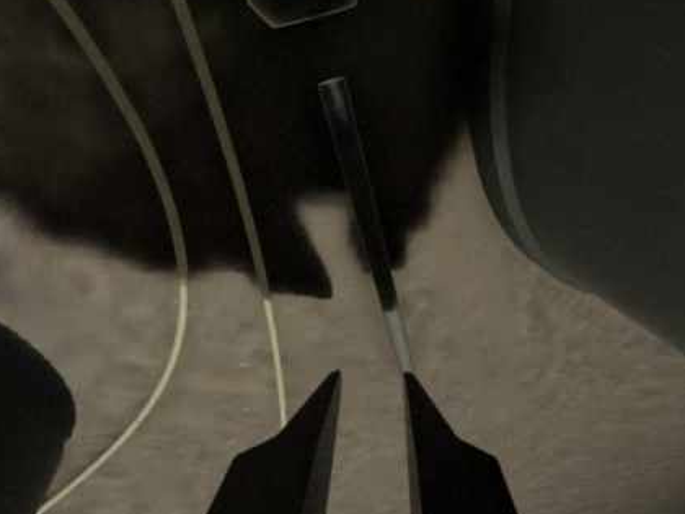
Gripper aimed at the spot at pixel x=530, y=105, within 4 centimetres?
no
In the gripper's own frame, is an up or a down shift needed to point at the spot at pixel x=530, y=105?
up
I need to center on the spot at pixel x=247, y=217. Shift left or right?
left
